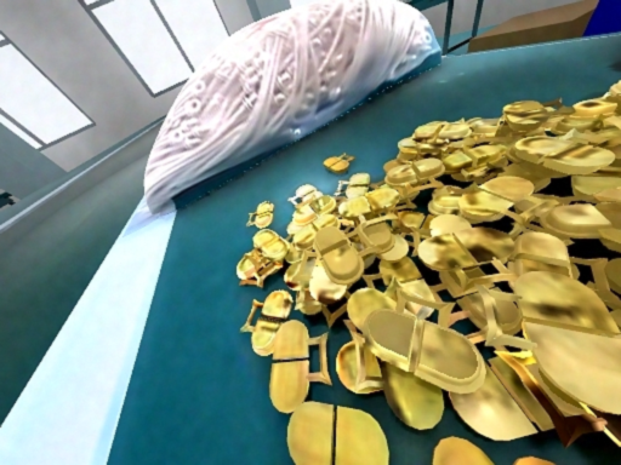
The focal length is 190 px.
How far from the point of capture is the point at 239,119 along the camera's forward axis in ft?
0.477

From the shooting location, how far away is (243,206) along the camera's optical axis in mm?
125

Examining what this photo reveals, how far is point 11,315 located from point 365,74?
33.0 cm

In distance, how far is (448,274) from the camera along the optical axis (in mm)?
52

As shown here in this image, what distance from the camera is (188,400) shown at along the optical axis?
0.055 meters

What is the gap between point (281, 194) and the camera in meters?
0.119

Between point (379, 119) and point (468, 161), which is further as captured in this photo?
point (379, 119)

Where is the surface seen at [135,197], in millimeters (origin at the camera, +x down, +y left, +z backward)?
(-45, 226, -245)

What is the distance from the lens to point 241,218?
0.377 ft

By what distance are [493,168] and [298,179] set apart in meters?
0.093

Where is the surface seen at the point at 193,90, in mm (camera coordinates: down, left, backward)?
(-100, 82, -133)

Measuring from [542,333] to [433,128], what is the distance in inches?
2.95

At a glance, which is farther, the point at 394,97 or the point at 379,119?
the point at 394,97

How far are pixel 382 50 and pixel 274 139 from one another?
0.390 feet

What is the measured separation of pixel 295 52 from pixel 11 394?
0.245m

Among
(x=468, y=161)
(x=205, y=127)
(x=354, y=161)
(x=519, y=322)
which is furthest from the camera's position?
(x=205, y=127)

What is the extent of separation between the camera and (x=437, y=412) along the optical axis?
33mm

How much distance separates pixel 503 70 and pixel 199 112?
0.220m

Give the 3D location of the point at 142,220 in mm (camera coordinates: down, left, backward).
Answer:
(-10, 142, -161)

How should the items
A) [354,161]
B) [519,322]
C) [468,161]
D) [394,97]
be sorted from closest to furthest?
[519,322]
[468,161]
[354,161]
[394,97]

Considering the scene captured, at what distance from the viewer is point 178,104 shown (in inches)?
5.41

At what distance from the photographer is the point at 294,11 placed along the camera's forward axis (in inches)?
5.49

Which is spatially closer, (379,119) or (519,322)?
(519,322)
